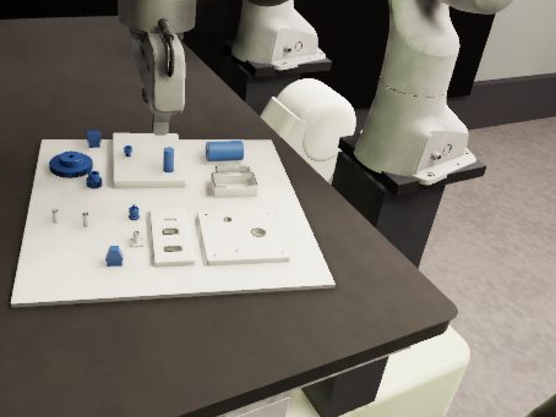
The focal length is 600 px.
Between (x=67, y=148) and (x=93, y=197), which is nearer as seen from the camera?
(x=93, y=197)

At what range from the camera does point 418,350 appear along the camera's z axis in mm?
1545

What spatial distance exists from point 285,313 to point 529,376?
5.096 feet

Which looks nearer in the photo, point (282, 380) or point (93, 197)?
point (282, 380)

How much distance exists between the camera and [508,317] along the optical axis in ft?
7.228

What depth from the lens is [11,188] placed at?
86.3 cm

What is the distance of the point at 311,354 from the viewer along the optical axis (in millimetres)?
675

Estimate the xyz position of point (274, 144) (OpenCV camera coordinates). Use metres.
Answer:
(-0.005, -0.114, 1.073)

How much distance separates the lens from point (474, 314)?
2.191 meters

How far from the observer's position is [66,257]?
747mm

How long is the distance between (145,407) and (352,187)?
1.943ft

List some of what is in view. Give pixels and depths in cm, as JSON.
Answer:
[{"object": "large blue cylinder", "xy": [216, 148], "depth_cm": 96.4}, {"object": "white task board", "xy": [244, 218], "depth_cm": 84.9}, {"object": "large blue disc", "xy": [71, 158], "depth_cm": 90.1}]

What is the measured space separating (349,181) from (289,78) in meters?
0.423

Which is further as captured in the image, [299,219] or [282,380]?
[299,219]

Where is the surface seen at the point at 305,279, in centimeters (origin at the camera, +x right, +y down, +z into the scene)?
(3.5, 9.1, 76.9)

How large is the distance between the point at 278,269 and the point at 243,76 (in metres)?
0.692

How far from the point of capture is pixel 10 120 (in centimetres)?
102.7

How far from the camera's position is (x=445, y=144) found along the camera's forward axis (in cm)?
101.4
